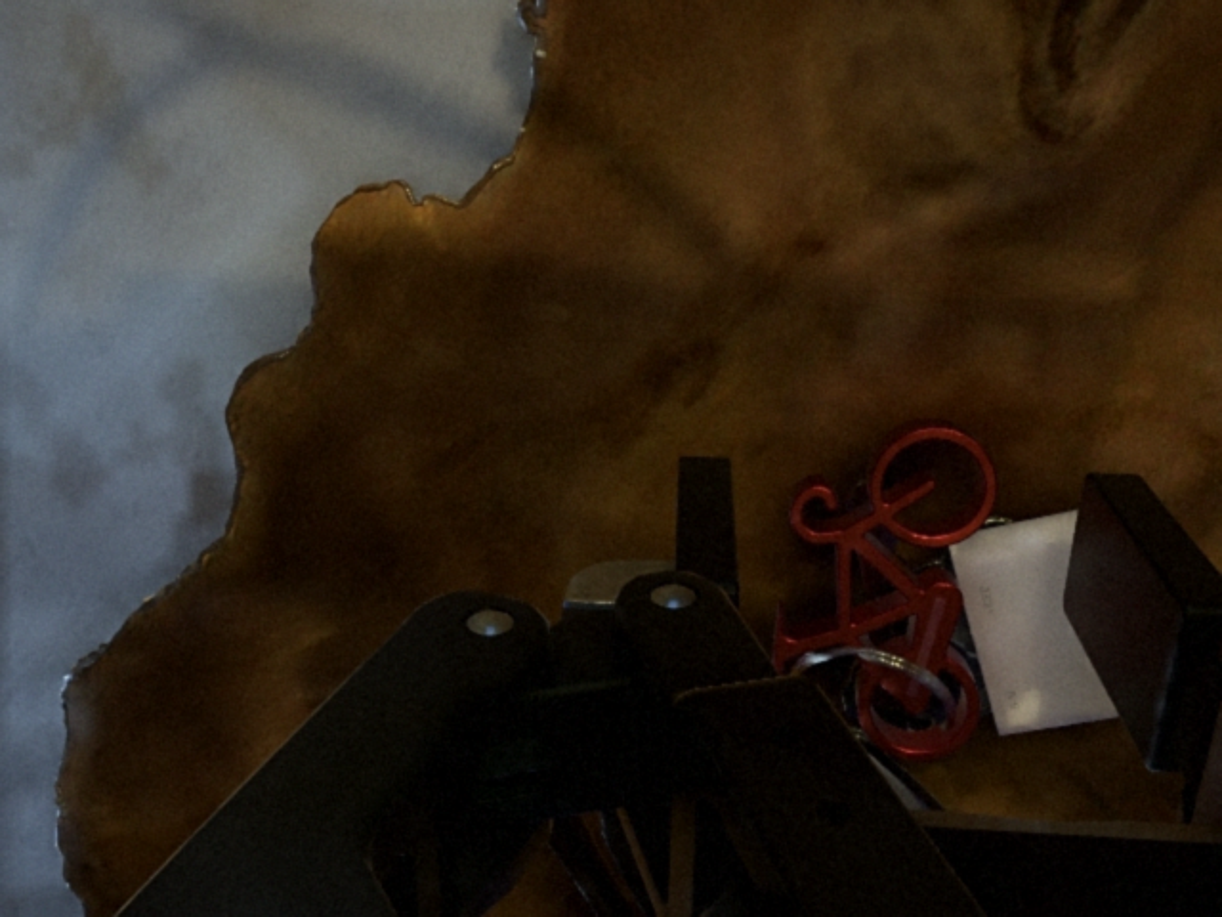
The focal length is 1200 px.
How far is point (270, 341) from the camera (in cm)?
20.4
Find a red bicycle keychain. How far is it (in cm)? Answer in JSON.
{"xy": [915, 608], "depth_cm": 19.2}
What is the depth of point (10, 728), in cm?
24.1
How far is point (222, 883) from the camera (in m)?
0.08
